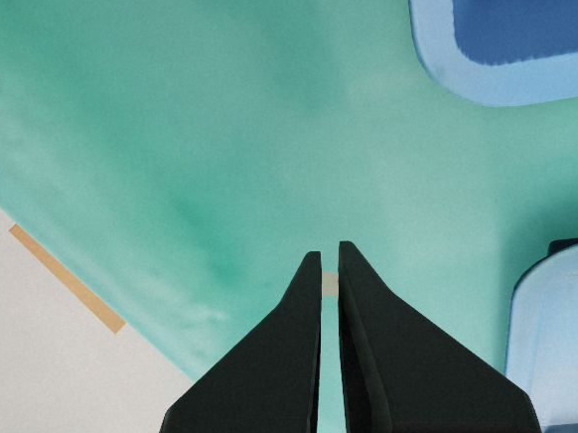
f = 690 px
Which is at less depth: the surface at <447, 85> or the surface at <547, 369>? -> The surface at <447, 85>
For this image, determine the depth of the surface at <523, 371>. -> 227 mm
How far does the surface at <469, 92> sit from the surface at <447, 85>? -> 5 mm
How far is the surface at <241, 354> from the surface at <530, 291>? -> 115 mm
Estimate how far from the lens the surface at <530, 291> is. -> 195 mm
